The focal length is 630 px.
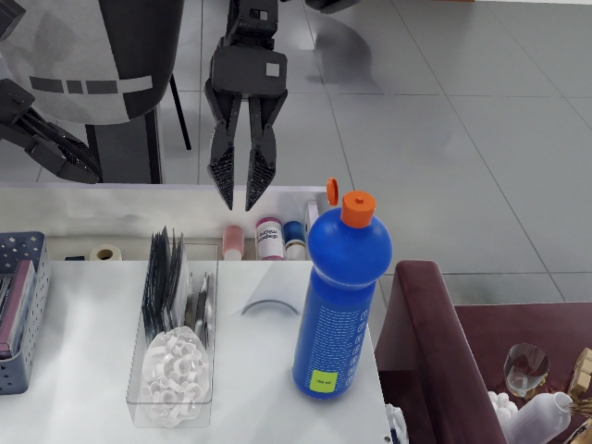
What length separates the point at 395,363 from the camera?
1308mm

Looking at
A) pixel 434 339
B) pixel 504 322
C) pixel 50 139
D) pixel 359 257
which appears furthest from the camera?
pixel 504 322

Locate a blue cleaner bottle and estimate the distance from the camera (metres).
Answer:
(332, 359), 0.646 metres

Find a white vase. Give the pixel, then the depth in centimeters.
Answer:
(553, 419), 113.5 centimeters

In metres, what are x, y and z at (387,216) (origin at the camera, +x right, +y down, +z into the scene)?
(0.358, -0.020, 2.486)

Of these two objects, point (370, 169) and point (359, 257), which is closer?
point (359, 257)

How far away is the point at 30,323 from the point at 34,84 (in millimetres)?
434

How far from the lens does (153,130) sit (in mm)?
1294

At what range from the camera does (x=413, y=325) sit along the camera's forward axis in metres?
1.18

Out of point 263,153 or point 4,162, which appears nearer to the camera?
point 263,153

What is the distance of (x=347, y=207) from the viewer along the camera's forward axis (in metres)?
0.54

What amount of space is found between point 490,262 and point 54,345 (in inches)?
74.61

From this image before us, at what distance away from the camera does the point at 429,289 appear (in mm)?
1239

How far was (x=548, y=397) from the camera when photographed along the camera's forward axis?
115.5 cm

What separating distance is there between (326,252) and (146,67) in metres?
0.55

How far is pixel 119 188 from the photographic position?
1002mm

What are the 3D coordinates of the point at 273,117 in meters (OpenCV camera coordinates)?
(-0.025, -0.116, 0.697)

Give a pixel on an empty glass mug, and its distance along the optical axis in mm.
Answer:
(524,374), 1301 mm

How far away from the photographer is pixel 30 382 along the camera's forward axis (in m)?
0.69

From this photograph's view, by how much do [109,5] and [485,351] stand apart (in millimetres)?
1077
